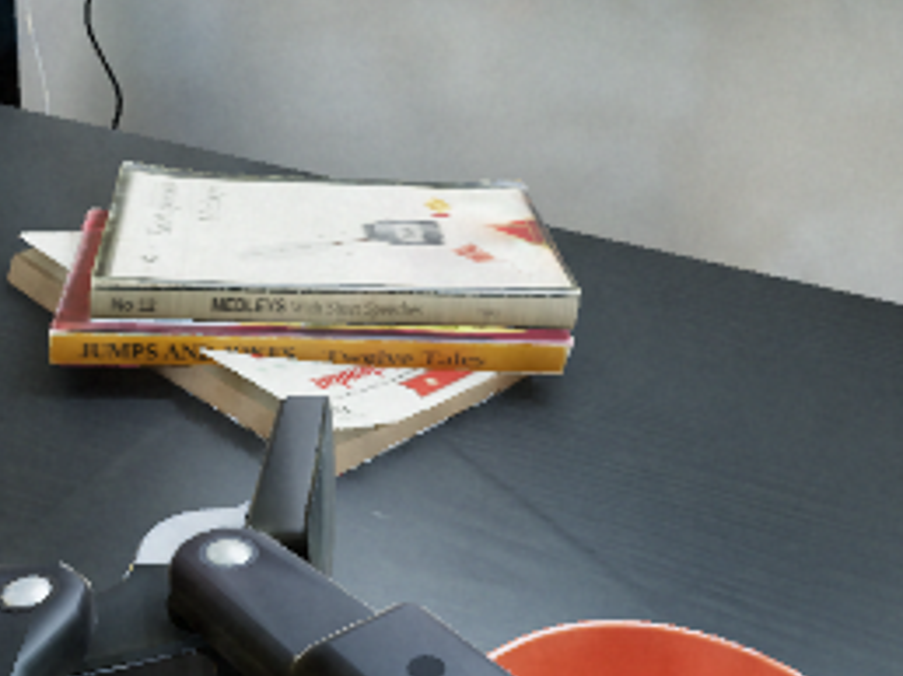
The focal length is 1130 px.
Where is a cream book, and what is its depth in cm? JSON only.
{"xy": [260, 264], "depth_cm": 41.7}
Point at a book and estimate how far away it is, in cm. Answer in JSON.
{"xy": [411, 401], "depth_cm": 39.0}
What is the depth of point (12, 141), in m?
0.630
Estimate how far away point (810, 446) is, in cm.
41.0
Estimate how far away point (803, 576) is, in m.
0.342
